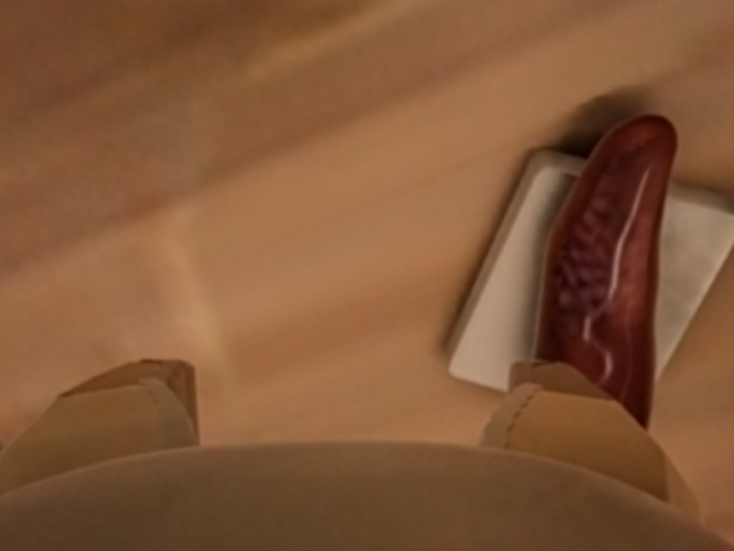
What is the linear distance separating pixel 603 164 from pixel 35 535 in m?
0.25

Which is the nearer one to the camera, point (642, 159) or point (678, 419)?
point (642, 159)

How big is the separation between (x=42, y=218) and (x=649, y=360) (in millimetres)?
225

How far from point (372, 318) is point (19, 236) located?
137 mm

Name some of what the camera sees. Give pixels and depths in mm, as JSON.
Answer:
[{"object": "dark red pepper", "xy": [616, 210], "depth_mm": 287}]

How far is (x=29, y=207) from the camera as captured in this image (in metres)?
0.35

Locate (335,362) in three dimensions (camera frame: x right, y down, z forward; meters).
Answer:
(-0.013, 0.035, 0.375)

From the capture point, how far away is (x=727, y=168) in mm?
318

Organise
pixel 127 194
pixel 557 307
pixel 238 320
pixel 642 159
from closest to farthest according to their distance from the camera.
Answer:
pixel 642 159, pixel 557 307, pixel 127 194, pixel 238 320

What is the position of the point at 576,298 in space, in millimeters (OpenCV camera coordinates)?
(67, 7, 300)

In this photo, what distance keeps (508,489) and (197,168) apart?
0.913 ft

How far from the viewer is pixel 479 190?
0.33 meters

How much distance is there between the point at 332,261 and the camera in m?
0.35

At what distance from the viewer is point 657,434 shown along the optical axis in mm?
379

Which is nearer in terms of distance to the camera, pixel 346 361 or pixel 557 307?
pixel 557 307

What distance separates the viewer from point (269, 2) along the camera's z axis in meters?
0.30

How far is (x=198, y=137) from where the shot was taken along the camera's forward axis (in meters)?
0.33

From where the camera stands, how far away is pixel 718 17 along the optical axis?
0.29 meters
